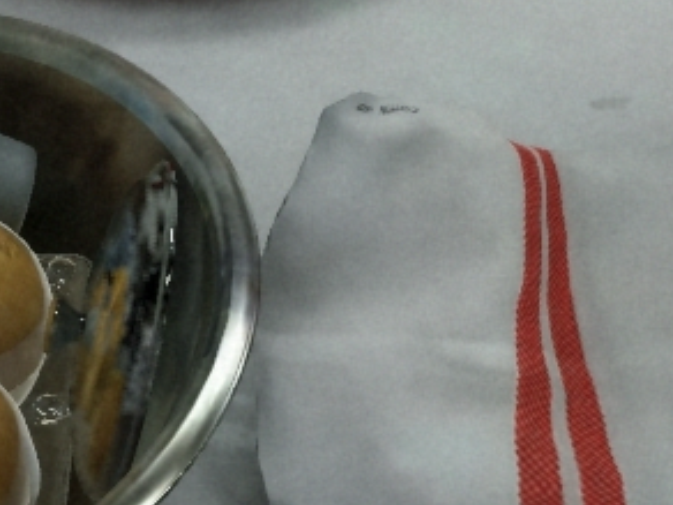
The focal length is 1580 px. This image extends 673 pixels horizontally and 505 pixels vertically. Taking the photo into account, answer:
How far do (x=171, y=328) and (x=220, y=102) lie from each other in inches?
5.38

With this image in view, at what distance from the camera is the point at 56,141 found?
0.427 metres

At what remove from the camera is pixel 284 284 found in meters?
0.398

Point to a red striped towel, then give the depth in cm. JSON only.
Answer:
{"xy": [607, 397], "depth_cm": 41.2}

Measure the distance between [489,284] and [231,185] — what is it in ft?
0.238

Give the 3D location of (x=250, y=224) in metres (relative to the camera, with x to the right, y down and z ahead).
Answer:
(-0.021, -0.007, 0.374)

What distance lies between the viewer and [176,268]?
399 millimetres

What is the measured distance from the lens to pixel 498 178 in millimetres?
412

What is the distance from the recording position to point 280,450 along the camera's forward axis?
39.4 centimetres

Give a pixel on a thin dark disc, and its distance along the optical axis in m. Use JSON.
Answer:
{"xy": [146, 234], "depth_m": 0.352}

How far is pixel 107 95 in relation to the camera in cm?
41.0

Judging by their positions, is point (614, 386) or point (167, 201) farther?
point (614, 386)

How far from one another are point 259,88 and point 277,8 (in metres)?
0.043

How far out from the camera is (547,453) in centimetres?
39.5

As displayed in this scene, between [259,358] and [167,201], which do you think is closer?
[167,201]

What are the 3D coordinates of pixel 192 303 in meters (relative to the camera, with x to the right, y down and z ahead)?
(-0.035, 0.012, 0.386)

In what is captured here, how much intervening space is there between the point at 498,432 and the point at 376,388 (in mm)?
32

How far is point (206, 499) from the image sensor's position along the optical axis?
1.357 ft
